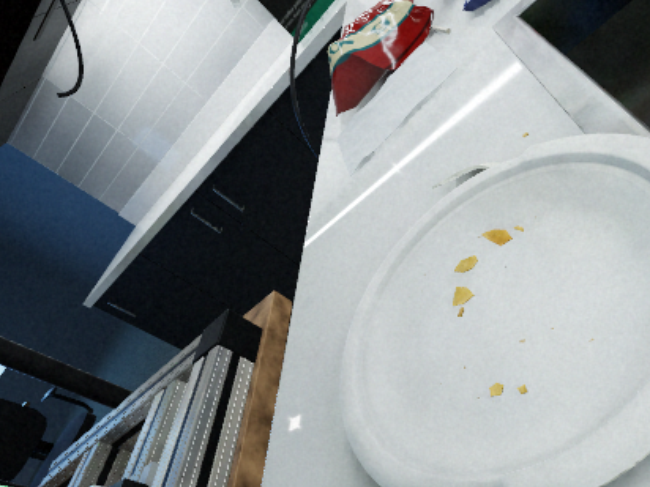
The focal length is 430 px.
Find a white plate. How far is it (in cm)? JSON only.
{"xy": [557, 361], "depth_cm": 13.6}
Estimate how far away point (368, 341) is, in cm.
19.8
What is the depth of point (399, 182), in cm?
29.3
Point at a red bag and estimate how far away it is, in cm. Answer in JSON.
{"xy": [388, 19], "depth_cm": 45.1}
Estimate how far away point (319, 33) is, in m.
1.179
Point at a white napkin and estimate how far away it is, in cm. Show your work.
Pixel: (384, 114)
Opposite edges: (342, 154), (441, 54)
Size in pixels = sqrt((441 - 342)^2 + (154 - 54)^2) = 141 px
Real size ≈ 12.1 cm
Depth = focal length * real size / size in pixels = 430 * 12.1 / 141 = 36.9 cm
